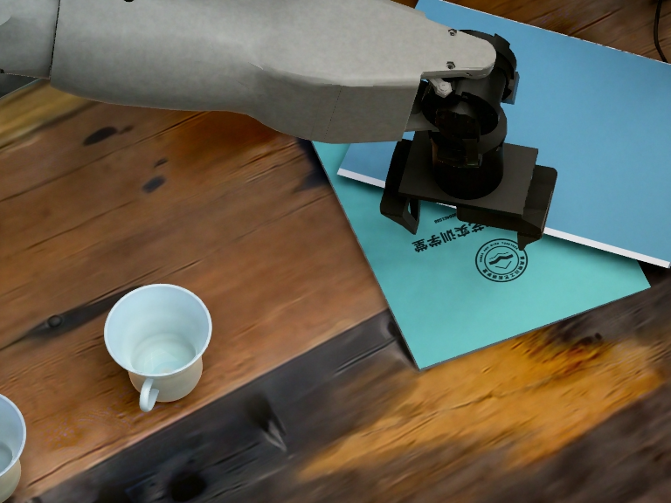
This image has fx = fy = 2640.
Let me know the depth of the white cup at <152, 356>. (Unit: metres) 2.21 m
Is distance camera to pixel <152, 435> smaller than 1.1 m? no
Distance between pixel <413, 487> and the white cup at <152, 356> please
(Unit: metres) 0.25 m
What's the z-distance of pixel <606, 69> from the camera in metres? 2.34 m
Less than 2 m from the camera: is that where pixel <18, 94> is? no
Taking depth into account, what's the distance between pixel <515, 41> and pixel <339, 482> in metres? 0.46 m
